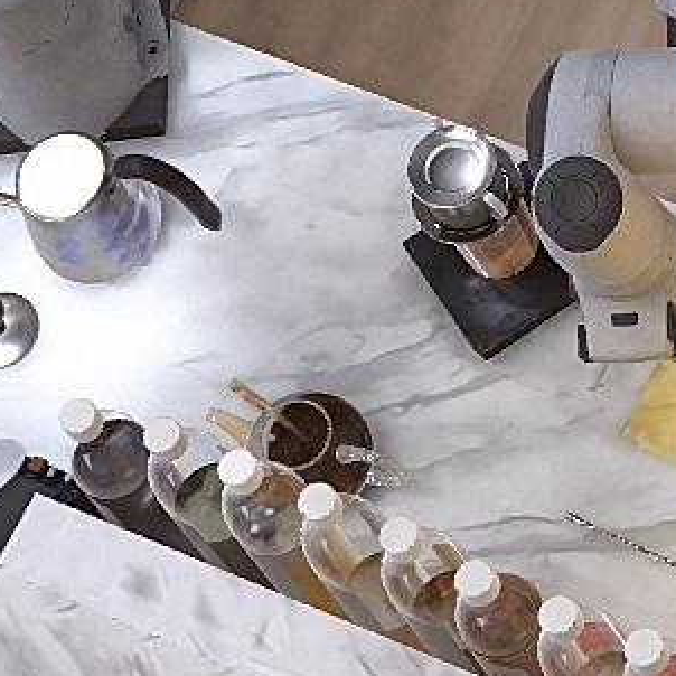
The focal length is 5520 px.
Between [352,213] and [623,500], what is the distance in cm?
37.5

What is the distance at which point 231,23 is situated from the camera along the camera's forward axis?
19.022 feet

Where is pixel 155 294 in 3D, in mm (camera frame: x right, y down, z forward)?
(-156, -37, 4714)

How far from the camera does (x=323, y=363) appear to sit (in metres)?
4.639

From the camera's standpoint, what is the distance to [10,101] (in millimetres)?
4743

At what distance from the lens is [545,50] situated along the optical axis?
567.4cm

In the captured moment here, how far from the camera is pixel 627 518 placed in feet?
14.752

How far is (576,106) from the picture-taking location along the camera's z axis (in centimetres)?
414.5

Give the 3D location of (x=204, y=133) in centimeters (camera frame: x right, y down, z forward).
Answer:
(-11.5, -17.7, 476.7)

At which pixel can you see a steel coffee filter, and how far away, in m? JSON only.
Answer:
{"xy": [486, 207], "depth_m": 4.492}

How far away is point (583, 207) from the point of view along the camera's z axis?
4102 millimetres

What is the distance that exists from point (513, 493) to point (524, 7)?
1.258 metres

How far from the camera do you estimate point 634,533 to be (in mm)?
4489

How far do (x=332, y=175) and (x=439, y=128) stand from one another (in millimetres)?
233

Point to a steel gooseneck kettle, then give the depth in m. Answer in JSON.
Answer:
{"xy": [99, 229], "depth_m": 4.673}

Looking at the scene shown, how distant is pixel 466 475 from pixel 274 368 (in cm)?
20.6
